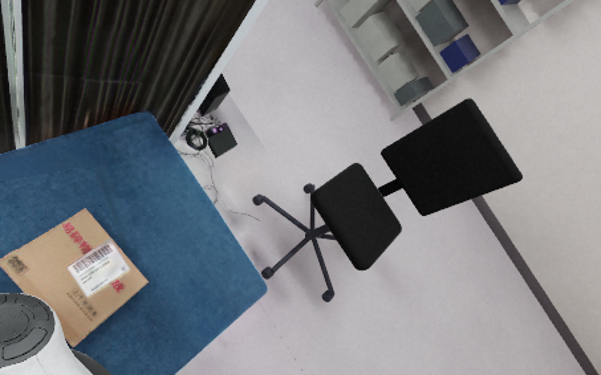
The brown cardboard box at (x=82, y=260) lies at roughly 0.6 metres from the camera.
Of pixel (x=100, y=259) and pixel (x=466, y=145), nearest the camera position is pixel (x=100, y=259).
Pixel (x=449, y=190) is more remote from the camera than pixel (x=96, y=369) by 1.5 metres.
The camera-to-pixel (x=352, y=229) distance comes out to 1.6 metres.
